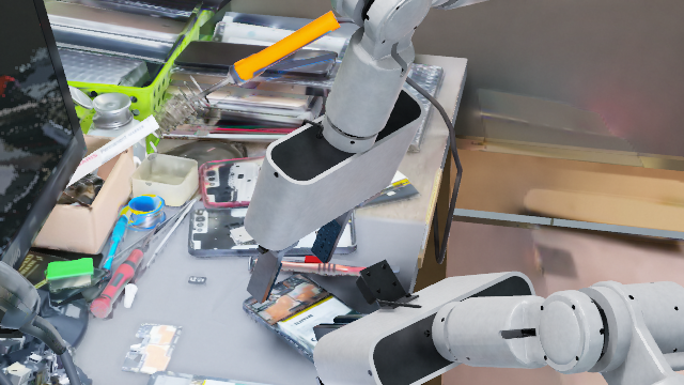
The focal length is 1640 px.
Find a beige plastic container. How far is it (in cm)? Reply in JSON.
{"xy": [150, 176], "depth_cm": 164.3}
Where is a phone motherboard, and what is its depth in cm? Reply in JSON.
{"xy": [159, 347], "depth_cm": 142.0}
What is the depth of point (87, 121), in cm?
168.1
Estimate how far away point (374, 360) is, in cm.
121.4
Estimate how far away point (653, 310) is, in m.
1.142
